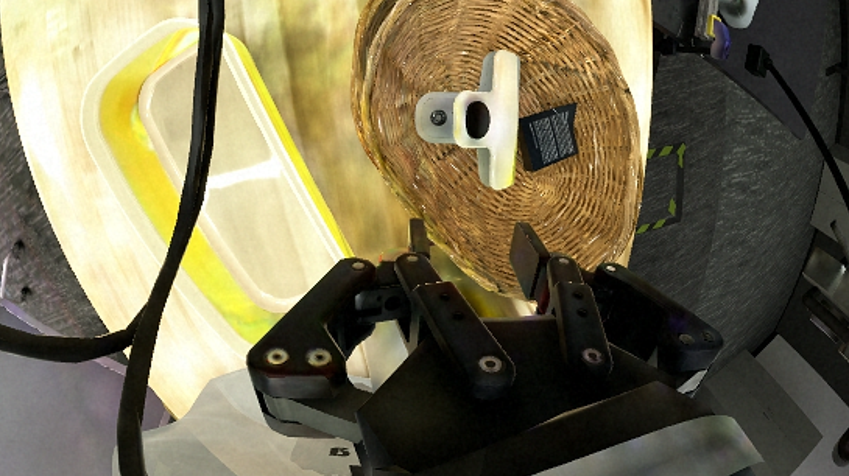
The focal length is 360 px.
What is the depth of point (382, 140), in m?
0.19
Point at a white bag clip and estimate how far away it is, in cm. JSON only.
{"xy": [493, 123], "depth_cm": 19.7}
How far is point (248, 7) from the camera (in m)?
0.20
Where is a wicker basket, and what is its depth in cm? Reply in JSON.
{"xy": [410, 19], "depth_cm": 16.7}
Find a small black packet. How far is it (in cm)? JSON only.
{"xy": [552, 143], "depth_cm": 23.8}
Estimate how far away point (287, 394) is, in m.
0.07
